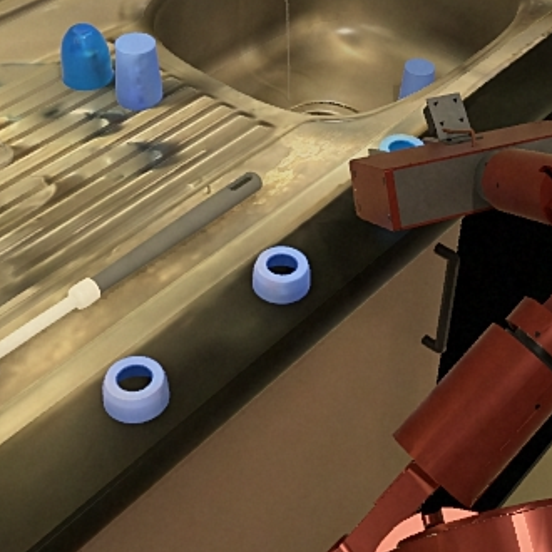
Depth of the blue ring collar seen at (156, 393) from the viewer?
About 75.0 cm
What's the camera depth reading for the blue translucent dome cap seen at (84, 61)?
About 102.5 cm
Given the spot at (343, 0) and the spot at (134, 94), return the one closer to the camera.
The spot at (134, 94)
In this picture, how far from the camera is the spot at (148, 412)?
About 75.3 cm
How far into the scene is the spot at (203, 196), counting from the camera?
About 93.9 cm
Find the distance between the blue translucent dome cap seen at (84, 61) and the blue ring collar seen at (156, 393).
About 40.3 cm
